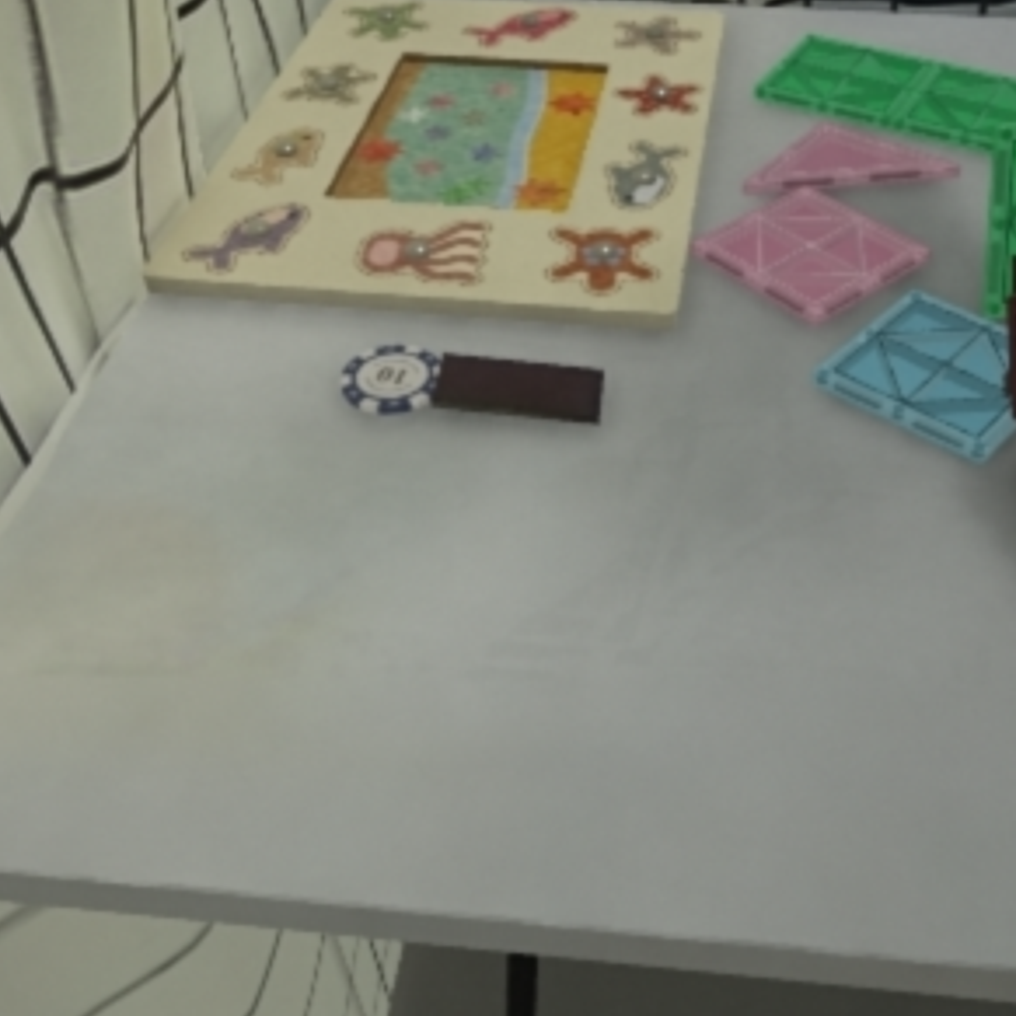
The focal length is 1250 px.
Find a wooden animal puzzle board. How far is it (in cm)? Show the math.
Position in the image: (459, 130)
Endpoints: (233, 138), (701, 171)
Size in the image = sqrt((701 - 233)^2 + (171 - 138)^2) = 469 px
Physical size: about 22.5 cm
Depth = focal length * physical size / size in the image = 1250 * 22.5 / 469 = 60.0 cm
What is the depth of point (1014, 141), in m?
0.478
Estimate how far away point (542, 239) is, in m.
0.537
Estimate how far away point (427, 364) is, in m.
0.484
